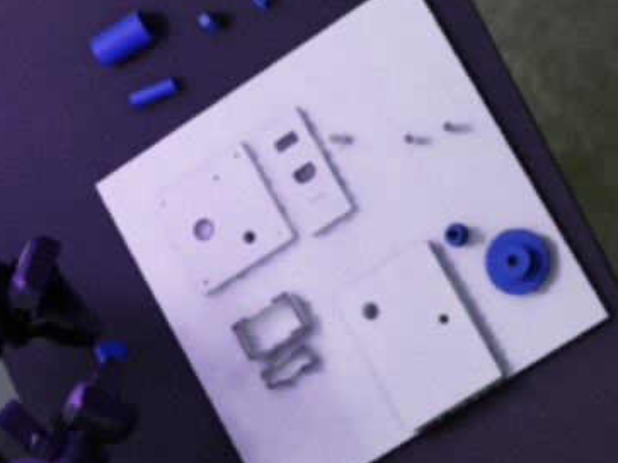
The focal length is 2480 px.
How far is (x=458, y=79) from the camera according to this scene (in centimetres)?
235.2

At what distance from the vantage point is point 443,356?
7.638ft

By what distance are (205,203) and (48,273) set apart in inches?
9.78

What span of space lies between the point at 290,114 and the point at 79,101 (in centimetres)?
23.6

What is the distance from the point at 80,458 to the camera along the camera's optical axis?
2242 millimetres

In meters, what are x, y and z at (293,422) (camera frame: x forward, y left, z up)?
(2.392, 0.015, -0.185)

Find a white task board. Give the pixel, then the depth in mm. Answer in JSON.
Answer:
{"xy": [249, 252], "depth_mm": 2409}

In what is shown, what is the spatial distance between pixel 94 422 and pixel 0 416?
0.096m

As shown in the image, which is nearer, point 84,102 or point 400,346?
point 400,346

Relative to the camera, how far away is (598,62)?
123.45 inches

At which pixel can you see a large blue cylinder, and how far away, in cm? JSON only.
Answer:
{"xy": [128, 33], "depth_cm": 245.0}

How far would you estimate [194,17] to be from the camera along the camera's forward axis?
2461 mm

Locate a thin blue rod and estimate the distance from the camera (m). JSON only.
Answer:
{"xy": [172, 87], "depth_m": 2.451}

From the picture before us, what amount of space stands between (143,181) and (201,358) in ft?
0.613

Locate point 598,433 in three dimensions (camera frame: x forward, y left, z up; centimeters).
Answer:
(229.2, -26.7, -18.6)

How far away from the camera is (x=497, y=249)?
7.608 feet

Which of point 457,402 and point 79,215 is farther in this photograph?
point 79,215

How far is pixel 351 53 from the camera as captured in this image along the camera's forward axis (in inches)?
94.20

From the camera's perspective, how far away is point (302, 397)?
7.844ft
